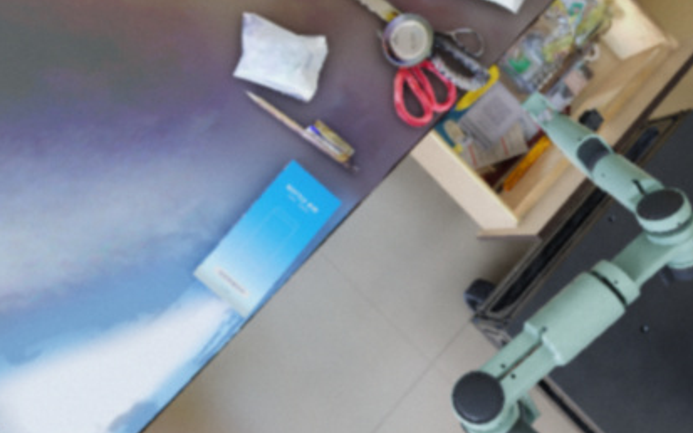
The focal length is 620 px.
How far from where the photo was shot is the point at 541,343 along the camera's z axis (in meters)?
0.750

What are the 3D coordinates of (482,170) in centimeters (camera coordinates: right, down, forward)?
(25.2, -8.7, 116.9)

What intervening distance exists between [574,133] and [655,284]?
14.49 inches

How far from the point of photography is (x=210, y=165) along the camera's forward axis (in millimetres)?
758

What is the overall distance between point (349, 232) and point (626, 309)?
21.26 inches

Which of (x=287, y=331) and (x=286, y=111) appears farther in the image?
(x=287, y=331)

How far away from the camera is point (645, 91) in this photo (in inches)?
43.06

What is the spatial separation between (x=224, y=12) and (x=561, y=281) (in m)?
0.672

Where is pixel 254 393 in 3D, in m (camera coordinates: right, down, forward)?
(-0.187, 0.355, 1.267)

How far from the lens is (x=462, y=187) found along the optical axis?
3.598 ft

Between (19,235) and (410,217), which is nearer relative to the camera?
(19,235)

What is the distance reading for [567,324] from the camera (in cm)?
72.5

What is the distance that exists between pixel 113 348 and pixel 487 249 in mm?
895

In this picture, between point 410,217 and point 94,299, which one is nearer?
point 94,299

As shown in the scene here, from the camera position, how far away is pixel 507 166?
115.9cm

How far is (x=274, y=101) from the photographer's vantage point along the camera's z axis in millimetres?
780

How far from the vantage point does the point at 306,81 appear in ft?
2.521
